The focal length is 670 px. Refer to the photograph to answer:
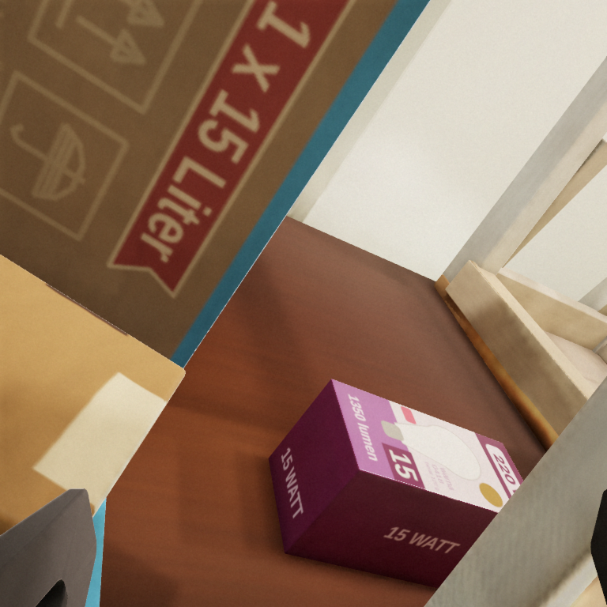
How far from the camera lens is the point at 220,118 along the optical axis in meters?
0.306

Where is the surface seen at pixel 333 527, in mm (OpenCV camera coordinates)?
(15, 113, 335)

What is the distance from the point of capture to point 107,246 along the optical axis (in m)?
0.340

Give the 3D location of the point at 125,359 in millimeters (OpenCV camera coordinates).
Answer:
(-57, 18, 212)

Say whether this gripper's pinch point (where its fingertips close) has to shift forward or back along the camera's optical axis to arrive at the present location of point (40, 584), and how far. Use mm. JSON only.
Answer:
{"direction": "back", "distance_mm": 23}

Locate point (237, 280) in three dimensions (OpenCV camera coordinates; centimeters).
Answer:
(-3.4, -1.2, 34.1)

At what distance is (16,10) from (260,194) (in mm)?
134

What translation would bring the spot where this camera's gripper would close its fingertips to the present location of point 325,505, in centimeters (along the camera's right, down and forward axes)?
(0.3, 6.2, 21.0)

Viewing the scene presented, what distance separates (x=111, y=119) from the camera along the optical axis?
1.023 feet

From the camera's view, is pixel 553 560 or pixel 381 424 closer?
pixel 553 560

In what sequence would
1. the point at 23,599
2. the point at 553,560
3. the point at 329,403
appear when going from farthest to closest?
the point at 329,403 > the point at 553,560 > the point at 23,599

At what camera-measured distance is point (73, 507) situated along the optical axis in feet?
0.346

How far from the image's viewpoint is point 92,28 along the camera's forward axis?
0.295 metres

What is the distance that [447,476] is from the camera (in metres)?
0.352

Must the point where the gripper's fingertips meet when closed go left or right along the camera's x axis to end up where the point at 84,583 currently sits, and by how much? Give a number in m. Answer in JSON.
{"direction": "left", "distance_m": 0.044}

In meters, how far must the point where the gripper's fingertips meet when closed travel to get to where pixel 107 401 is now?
0.101

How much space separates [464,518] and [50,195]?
0.885 feet

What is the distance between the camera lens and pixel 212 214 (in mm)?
327

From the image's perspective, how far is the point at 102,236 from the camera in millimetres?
338

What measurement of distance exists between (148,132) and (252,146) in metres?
0.050

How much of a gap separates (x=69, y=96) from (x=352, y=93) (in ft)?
0.429

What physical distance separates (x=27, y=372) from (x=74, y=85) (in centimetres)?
17.3

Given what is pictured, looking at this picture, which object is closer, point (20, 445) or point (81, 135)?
point (20, 445)

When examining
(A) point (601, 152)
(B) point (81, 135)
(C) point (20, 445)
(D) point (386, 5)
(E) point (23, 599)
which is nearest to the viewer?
(E) point (23, 599)

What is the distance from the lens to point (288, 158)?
1.021 feet

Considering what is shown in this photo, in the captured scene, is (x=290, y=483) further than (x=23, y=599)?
Yes

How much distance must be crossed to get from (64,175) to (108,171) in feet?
0.076
